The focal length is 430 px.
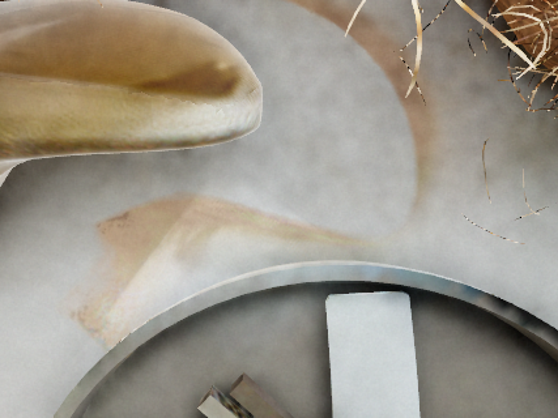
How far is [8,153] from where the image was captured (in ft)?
0.303

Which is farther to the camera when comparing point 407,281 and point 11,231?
point 11,231

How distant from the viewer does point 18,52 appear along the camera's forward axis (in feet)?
0.298

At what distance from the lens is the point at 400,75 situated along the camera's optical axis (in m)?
0.158

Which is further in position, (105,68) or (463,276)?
(463,276)

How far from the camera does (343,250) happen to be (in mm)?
164

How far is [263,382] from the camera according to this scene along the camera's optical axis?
0.522 ft

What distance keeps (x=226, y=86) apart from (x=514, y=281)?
13.3cm

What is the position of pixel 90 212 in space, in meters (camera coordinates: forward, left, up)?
(0.162, 0.073, -0.001)

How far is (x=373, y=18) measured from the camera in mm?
157

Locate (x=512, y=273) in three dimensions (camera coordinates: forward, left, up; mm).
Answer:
(165, -88, -24)

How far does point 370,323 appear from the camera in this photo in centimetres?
15.0

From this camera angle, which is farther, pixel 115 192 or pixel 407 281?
pixel 115 192

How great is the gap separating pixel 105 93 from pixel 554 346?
0.501 feet

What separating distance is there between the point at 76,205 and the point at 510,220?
165 millimetres

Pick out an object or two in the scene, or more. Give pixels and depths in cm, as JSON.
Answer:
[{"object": "white rectangular slab", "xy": [369, 323], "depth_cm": 15.0}]

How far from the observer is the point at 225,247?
0.537 feet

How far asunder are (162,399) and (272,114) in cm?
11.5
